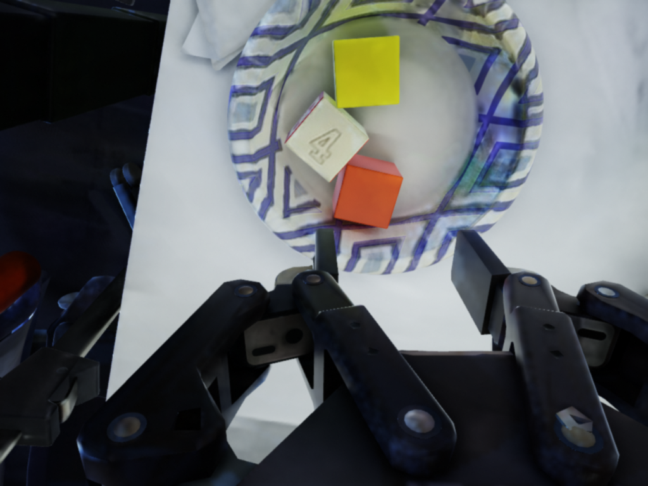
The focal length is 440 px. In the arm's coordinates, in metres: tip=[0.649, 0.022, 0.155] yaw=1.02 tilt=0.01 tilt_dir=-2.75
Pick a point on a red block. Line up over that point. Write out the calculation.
Red block: pixel (366, 184)
Going straight down, the gripper lands at: (374, 197)
Error right in the image: about -0.006 m
Error up in the image: about 0.007 m
Image right, in the arm's axes = (cos(yaw), sin(yaw)) = (cos(1.02), sin(1.02)) = (0.523, 0.852)
Image up, in the arm's axes = (-sin(yaw), cos(yaw)) = (-0.852, 0.523)
Move = error right * image right + error up * image up = -0.006 * (0.523, 0.852) + 0.007 * (-0.852, 0.523) = (-0.009, -0.001) m
Goal = tip + move = (0.649, 0.022) + (-0.009, -0.001) = (0.640, 0.021) m
Distance to move = sqrt((-0.009)^2 + (-0.001)^2) = 0.009 m
Lined up to begin with (within 0.02 m)? 0.009 < 0.02, so yes
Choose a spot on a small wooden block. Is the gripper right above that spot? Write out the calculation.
Small wooden block: pixel (328, 130)
Going straight down, the gripper lands at: (374, 197)
Error right in the image: about -0.025 m
Error up in the image: about 0.034 m
Image right, in the arm's axes = (cos(yaw), sin(yaw)) = (cos(1.02), sin(1.02)) = (0.523, 0.852)
Image up, in the arm's axes = (-sin(yaw), cos(yaw)) = (-0.852, 0.523)
Move = error right * image right + error up * image up = -0.025 * (0.523, 0.852) + 0.034 * (-0.852, 0.523) = (-0.042, -0.004) m
Goal = tip + move = (0.649, 0.022) + (-0.042, -0.004) = (0.607, 0.018) m
Distance to move = sqrt((-0.042)^2 + (-0.004)^2) = 0.042 m
Lined up (within 0.02 m)? 0.042 >= 0.02, so no
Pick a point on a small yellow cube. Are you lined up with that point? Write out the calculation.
Small yellow cube: pixel (376, 85)
Going straight down, the gripper lands at: (374, 197)
Error right in the image: about -0.003 m
Error up in the image: about 0.055 m
Image right, in the arm's axes = (cos(yaw), sin(yaw)) = (cos(1.02), sin(1.02)) = (0.523, 0.852)
Image up, in the arm's axes = (-sin(yaw), cos(yaw)) = (-0.852, 0.523)
Move = error right * image right + error up * image up = -0.003 * (0.523, 0.852) + 0.055 * (-0.852, 0.523) = (-0.048, 0.026) m
Goal = tip + move = (0.649, 0.022) + (-0.048, 0.026) = (0.601, 0.048) m
Distance to move = sqrt((-0.048)^2 + 0.026^2) = 0.055 m
Lined up (within 0.02 m)? 0.055 >= 0.02, so no
